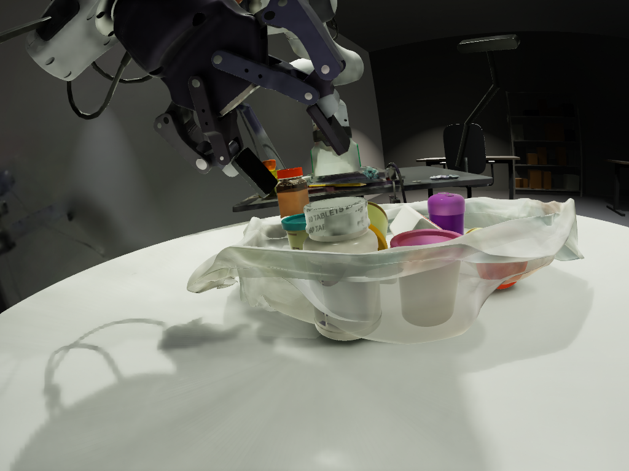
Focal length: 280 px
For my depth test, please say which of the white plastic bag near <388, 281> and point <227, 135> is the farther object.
point <227, 135>

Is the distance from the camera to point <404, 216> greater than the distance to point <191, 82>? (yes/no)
Yes

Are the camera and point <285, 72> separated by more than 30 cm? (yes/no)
No

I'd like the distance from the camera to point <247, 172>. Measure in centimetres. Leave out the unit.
19.7

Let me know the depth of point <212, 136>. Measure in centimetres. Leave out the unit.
17.9

